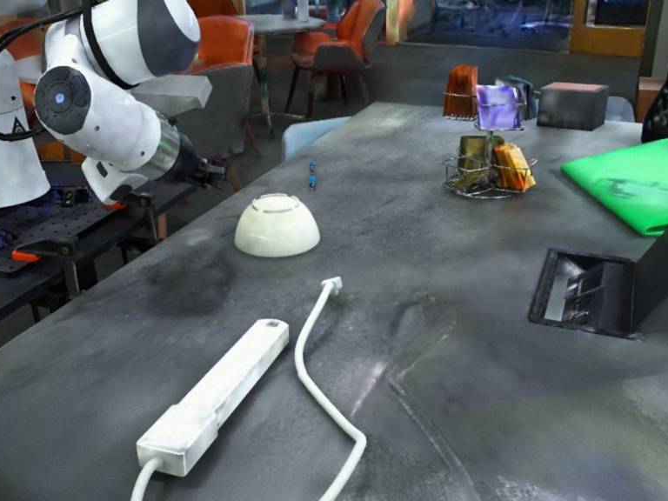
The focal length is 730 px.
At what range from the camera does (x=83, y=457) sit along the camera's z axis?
0.68m

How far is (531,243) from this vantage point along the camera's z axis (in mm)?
1097

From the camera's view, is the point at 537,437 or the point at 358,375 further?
the point at 358,375

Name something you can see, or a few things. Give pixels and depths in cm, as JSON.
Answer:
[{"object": "dark grey box", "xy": [581, 112], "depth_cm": 163.4}, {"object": "white bowl", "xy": [263, 230], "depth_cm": 106.1}, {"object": "white power strip", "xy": [174, 442], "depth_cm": 63.9}, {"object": "orange tea bags", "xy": [464, 76], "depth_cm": 124.9}]

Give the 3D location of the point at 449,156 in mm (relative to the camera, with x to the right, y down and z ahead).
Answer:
(236, -192, 1488)

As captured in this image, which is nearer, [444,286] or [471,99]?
[444,286]

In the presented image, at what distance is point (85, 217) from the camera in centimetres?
120.7

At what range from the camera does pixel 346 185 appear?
4.400 ft

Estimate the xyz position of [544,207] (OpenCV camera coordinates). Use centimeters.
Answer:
(35.6, -7.3, 122.8)

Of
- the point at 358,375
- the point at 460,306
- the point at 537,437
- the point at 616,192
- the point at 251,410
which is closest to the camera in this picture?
the point at 537,437

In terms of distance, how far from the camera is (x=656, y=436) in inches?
27.21

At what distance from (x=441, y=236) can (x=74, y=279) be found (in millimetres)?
552

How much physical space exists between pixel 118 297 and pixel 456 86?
67.1 centimetres

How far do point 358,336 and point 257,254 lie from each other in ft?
0.87

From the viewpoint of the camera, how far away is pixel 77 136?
0.78 m

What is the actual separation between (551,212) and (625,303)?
304 mm

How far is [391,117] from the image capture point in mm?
1778

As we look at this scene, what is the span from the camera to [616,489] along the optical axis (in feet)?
2.06
